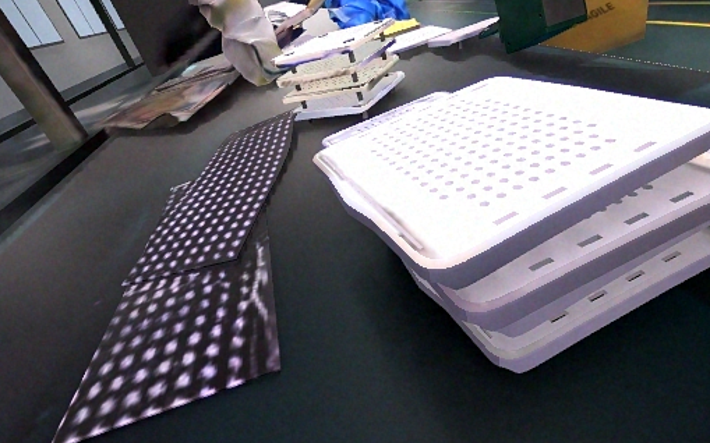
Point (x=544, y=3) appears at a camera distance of 14.7 inches.
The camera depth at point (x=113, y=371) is 8.5 inches.
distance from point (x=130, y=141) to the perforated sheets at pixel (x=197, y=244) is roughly 21.5 inches
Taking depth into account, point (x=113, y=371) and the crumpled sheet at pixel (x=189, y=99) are 28.3 inches apart.
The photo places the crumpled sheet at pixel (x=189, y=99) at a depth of 31.8 inches.
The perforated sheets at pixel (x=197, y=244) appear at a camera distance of 11.9 inches.
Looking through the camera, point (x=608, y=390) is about 5.4 inches away.
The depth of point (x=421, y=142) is 6.8 inches.
